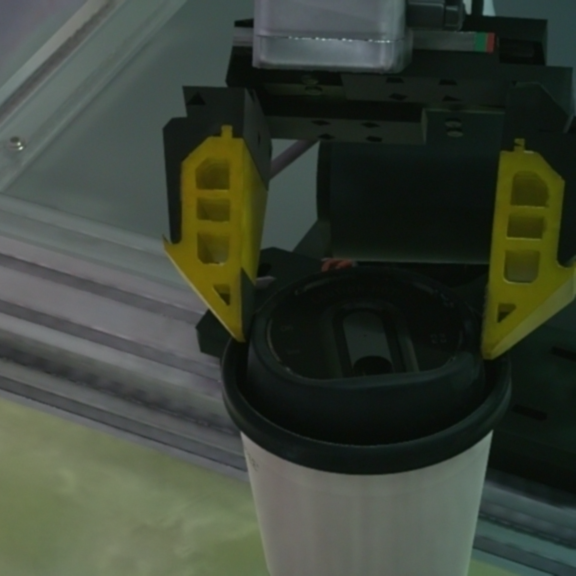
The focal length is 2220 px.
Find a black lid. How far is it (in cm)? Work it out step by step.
Pixel: (349, 409)
Edges: (221, 370), (511, 370)
Span in the image = 511 − 221 = 290 px
Actual span ≈ 8.9 cm
Distance from the camera = focal length × actual span / span in the image = 2220 × 8.9 / 290 = 68.1 cm
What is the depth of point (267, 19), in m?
0.623
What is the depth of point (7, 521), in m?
0.944
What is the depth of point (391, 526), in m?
0.686
